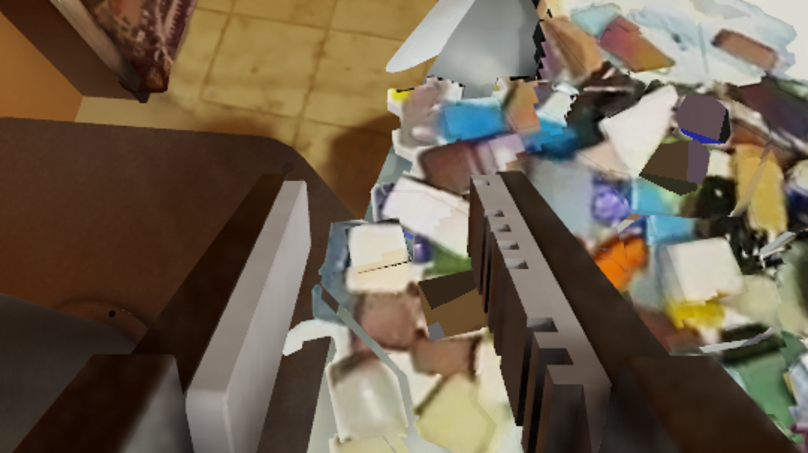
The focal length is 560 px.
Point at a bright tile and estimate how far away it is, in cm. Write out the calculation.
Pixel: (457, 115)
Edge pixels: (441, 124), (502, 112)
Size in pixels = √((502 − 441)² + (124 − 112)²) = 62 px
Actual size ≈ 1.4 cm
Distance from the camera = focal length × actual size / size in pixels = 560 × 1.4 / 62 = 12.6 cm
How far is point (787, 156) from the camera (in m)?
0.119
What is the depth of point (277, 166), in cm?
56.8
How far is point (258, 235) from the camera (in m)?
0.063
